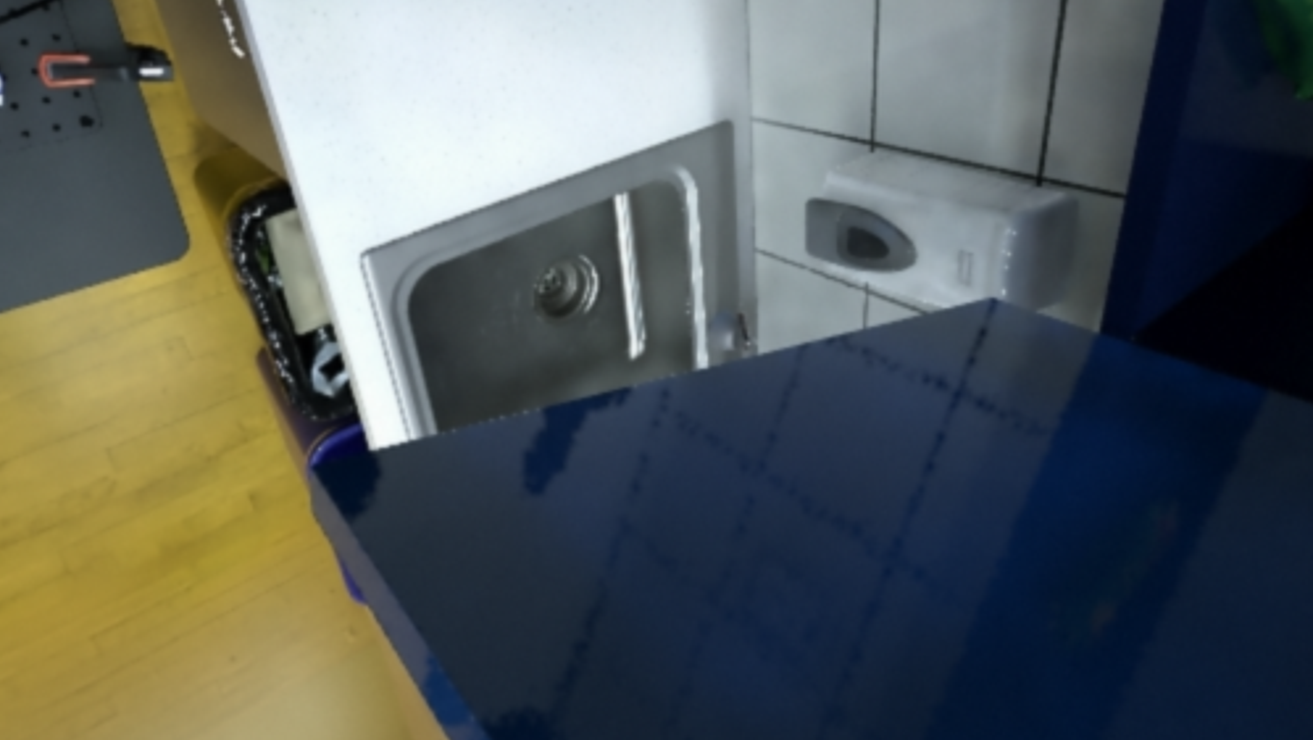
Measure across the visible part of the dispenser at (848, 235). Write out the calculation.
True span ≈ 13.5 cm
Edge pixels: (805, 221), (915, 257)
Span in the image = √((915 − 805)² + (257 − 221)²) = 116 px
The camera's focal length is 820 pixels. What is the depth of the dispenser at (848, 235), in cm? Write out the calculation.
Depth = focal length × true span / span in the image = 820 × 13.5 / 116 = 95.4 cm
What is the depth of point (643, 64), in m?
1.01
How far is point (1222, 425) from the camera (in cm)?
36.0
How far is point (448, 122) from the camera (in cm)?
89.4
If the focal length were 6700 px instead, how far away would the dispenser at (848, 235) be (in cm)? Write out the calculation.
Depth = focal length × true span / span in the image = 6700 × 13.5 / 116 = 779.7 cm
